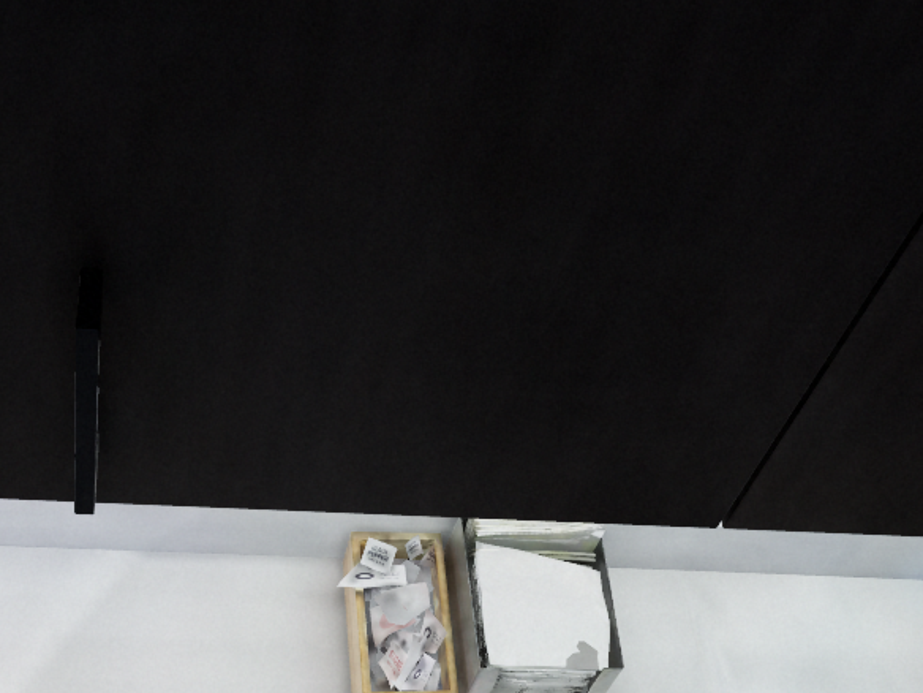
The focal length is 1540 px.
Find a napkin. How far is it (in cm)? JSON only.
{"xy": [550, 598], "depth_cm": 145.8}
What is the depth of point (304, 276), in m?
0.700
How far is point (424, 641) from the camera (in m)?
1.455
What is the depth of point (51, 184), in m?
0.638
